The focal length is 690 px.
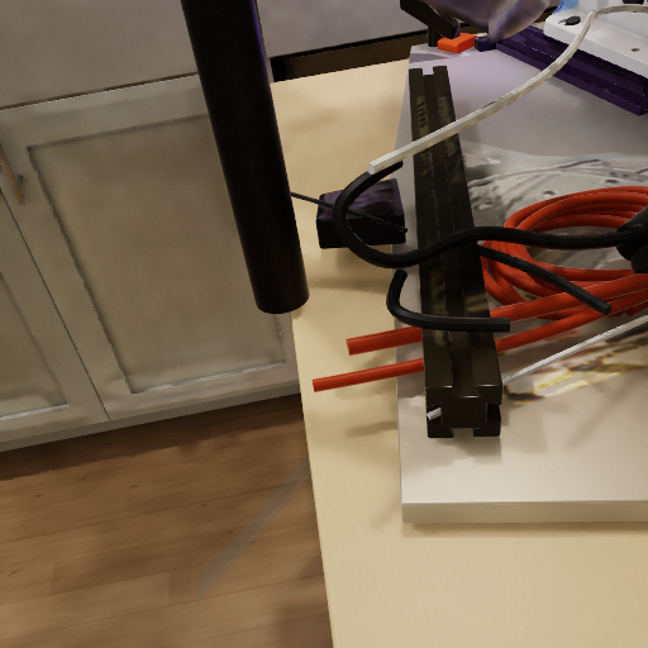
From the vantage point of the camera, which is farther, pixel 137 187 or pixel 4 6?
pixel 137 187

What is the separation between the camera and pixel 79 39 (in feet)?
2.88

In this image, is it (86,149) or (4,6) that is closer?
(4,6)

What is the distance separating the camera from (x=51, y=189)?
3.292 feet

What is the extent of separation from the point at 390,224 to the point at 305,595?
33.86 inches

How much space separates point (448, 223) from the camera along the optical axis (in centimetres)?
36.9

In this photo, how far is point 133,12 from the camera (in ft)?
2.84

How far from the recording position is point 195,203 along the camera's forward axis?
1.05 m

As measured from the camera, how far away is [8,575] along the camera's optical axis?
3.883ft

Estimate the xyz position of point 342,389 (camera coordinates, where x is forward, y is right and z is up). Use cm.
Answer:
(33.5, 0.9, -3.2)

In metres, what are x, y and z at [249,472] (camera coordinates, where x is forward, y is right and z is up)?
(1.290, -0.139, -0.280)

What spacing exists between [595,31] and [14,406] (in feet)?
3.69

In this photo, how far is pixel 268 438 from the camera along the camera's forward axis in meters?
1.35

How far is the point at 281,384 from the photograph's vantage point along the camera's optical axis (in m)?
1.30

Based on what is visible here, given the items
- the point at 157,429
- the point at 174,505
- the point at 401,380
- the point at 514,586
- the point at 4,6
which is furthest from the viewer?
the point at 157,429

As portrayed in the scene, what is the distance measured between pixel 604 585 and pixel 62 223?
970mm

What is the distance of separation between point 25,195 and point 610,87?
80.7 centimetres

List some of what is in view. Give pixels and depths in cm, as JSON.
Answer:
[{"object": "black cord", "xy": [341, 205], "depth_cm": 30.8}]
